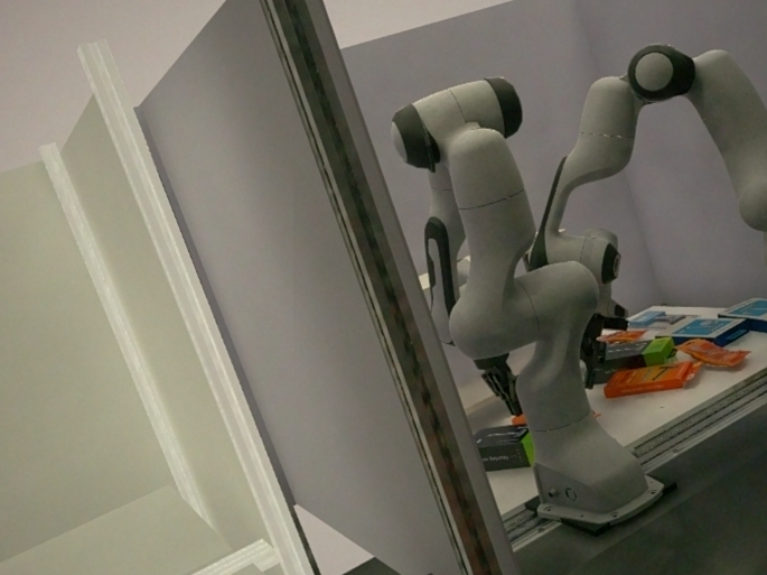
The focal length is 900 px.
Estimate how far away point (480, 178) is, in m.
1.374
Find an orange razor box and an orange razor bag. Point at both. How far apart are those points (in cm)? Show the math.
Orange razor box: at (672, 376), depth ≈ 189.7 cm
Orange razor bag: at (709, 355), depth ≈ 195.4 cm
Offset across the image ≈ 10.3 cm
Depth offset = 195.4 - 189.7 = 5.7 cm
Straight-line distance = sqrt(offset across the image^2 + depth offset^2) = sqrt(10.3^2 + 5.7^2) = 11.8 cm
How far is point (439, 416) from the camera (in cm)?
111.9
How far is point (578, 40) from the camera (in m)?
2.490
